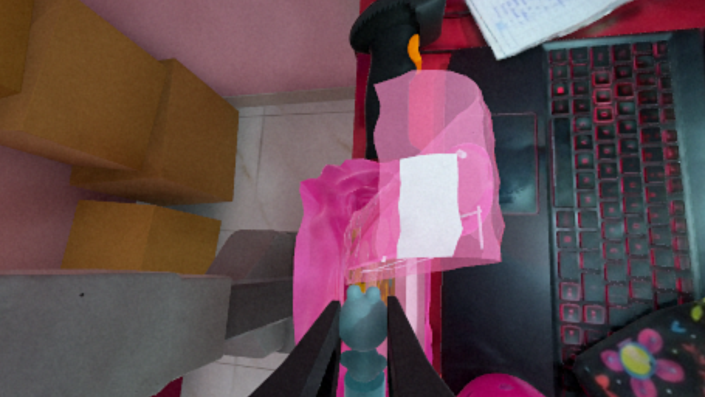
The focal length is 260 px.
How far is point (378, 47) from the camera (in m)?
0.279
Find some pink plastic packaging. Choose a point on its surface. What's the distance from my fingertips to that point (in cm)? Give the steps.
Where the fingertips would meet: at (363, 312), depth ~ 9.4 cm
Pink plastic packaging: at (451, 219), depth ~ 8.1 cm
Forward = object depth - fingertip depth = 8.1 - 9.4 = -1.3 cm
Right of the fingertips ~ 2.8 cm
Down from the fingertips ~ -3.2 cm
Straight-line distance = sqrt(forward**2 + right**2 + down**2) = sqrt((-1.3)**2 + 2.8**2 + (-3.2)**2) = 4.4 cm
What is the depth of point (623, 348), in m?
0.216
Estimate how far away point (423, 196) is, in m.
0.083
